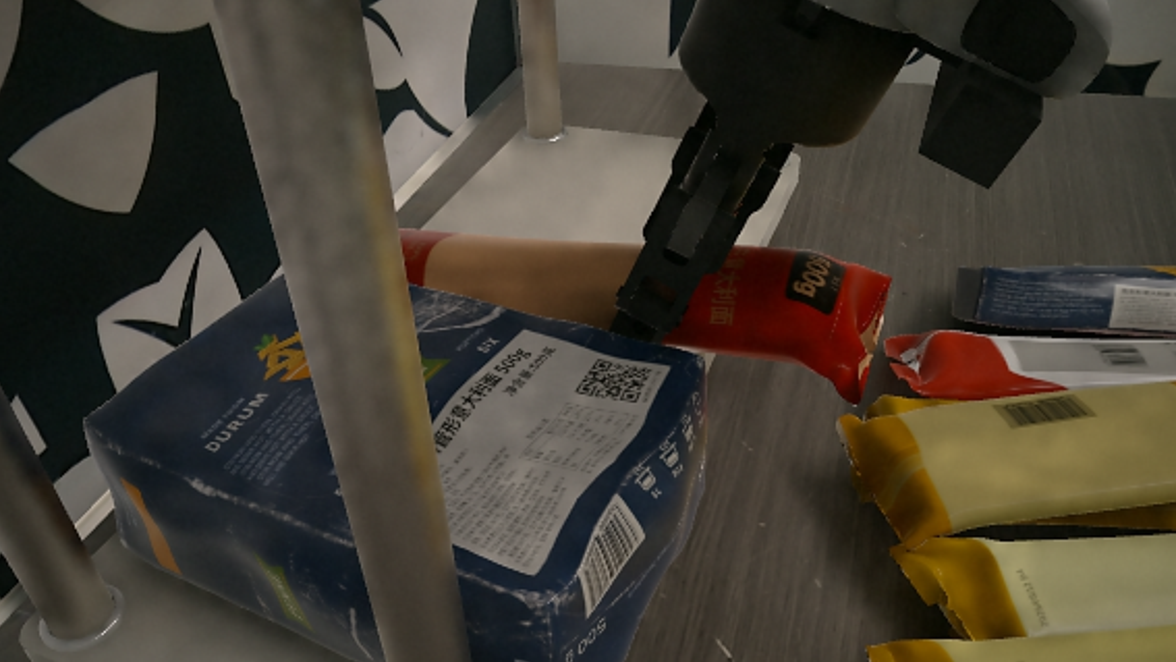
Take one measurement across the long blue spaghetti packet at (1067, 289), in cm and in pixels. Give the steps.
True span ≈ 3.5 cm
Opposite edges: (1067, 265), (1067, 329)
Span in pixels = 329 - 265 = 64 px
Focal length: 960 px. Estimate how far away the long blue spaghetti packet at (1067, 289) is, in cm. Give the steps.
Depth = focal length * true span / span in pixels = 960 * 3.5 / 64 = 52.5 cm
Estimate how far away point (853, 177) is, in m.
0.737
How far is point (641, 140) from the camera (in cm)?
66.1
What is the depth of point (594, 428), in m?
0.335
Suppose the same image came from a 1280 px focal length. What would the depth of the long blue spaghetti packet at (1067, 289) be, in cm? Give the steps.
Depth = focal length * true span / span in pixels = 1280 * 3.5 / 64 = 70.0 cm
